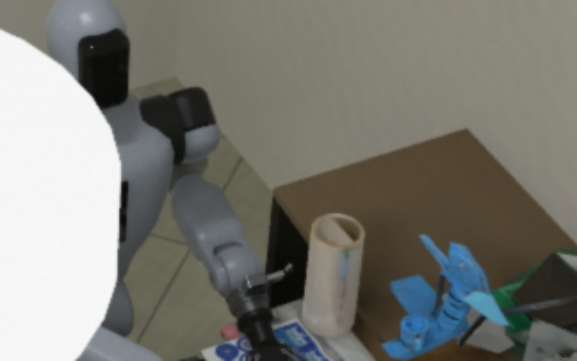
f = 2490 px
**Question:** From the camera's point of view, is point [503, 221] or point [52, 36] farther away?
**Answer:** point [503, 221]

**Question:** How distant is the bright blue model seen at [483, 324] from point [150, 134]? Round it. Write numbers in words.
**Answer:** seventy-eight centimetres

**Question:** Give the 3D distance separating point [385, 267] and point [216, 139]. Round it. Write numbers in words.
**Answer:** sixty centimetres

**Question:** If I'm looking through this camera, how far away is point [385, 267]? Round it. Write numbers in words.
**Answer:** four hundred ninety-five centimetres

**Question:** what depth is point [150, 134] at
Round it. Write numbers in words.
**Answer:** four hundred forty-three centimetres

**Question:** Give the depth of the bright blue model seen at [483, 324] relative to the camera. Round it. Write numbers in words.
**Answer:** four hundred seventy-four centimetres

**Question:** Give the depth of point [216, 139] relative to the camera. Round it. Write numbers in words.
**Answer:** four hundred fifty-two centimetres

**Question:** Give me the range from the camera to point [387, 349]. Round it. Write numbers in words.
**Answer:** four hundred fifty-eight centimetres

